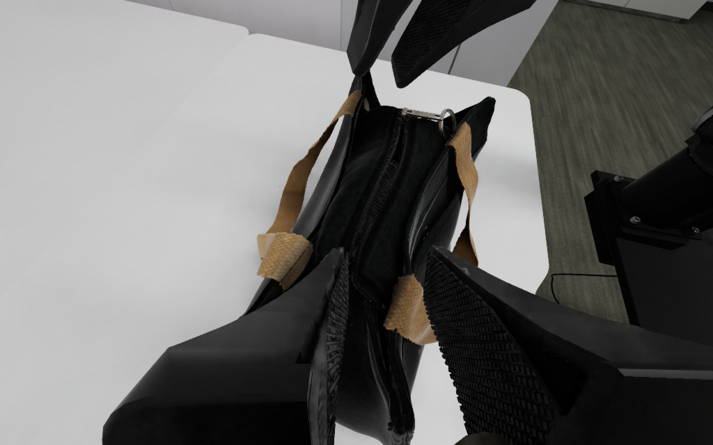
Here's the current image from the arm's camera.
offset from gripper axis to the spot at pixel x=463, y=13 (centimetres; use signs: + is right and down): (3.7, -10.0)
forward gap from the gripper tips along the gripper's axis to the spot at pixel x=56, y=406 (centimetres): 7.8
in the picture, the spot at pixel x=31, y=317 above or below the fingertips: below
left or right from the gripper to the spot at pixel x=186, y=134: left
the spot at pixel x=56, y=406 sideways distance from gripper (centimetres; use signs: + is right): -28.5
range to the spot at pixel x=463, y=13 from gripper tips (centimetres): 11.9
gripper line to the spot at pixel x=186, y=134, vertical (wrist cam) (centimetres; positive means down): -4.0
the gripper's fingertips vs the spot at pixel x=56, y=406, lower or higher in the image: higher
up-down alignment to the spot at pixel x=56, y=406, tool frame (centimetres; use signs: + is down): 18.8
